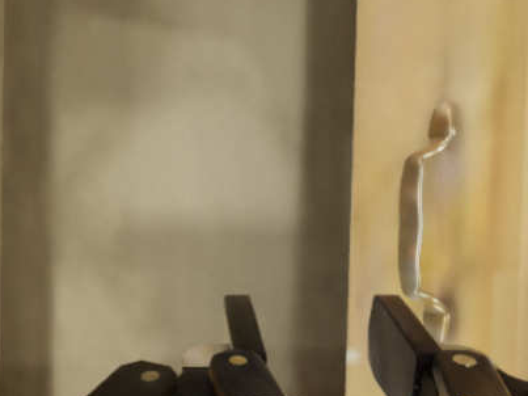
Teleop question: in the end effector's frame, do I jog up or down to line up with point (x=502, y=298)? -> down
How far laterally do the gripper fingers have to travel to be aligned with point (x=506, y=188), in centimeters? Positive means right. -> +10.9
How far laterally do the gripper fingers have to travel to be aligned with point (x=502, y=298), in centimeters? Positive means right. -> +10.7
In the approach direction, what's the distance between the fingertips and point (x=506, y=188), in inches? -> 4.2
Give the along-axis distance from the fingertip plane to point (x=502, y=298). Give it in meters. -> 0.091
